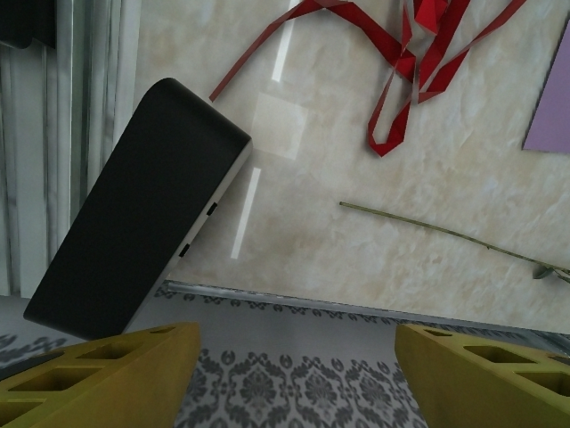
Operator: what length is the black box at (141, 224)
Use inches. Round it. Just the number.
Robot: 5
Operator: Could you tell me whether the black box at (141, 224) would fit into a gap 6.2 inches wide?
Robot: yep
